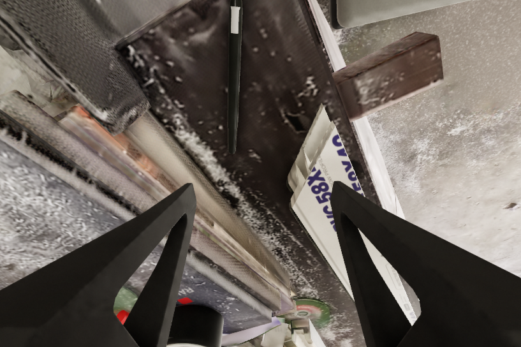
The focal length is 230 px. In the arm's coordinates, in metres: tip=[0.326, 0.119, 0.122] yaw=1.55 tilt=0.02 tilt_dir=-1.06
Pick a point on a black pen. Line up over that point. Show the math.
Black pen: pixel (232, 100)
Where the gripper would land: (263, 118)
Offset right in the image ≈ -0.023 m
Offset up in the image ≈ 0.020 m
Image right, in the arm's axes = (cos(yaw), sin(yaw)) = (cos(1.55), sin(1.55)) = (0.021, 1.000)
Image up, in the arm's axes = (-sin(yaw), cos(yaw)) = (-1.000, 0.021)
Move = offset right * image right + offset up * image up = -0.023 * (0.021, 1.000) + 0.020 * (-1.000, 0.021) = (-0.020, -0.023) m
New position = tip + move = (0.326, 0.119) + (-0.020, -0.023) = (0.306, 0.096) m
Length of the move = sqrt((-0.020)^2 + (-0.023)^2) = 0.030 m
Lined up already (within 0.02 m)? 0.030 >= 0.02, so no
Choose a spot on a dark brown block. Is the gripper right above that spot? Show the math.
Dark brown block: pixel (418, 59)
Where the gripper would land: (263, 118)
Offset right in the image ≈ 0.122 m
Offset up in the image ≈ 0.041 m
Image right, in the arm's axes = (cos(yaw), sin(yaw)) = (cos(1.55), sin(1.55)) = (0.021, 1.000)
Image up, in the arm's axes = (-sin(yaw), cos(yaw)) = (-1.000, 0.021)
Move = offset right * image right + offset up * image up = 0.122 * (0.021, 1.000) + 0.041 * (-1.000, 0.021) = (-0.038, 0.123) m
New position = tip + move = (0.326, 0.119) + (-0.038, 0.123) = (0.288, 0.242) m
Length of the move = sqrt((-0.038)^2 + 0.123^2) = 0.129 m
Lined up (within 0.02 m)? 0.129 >= 0.02, so no
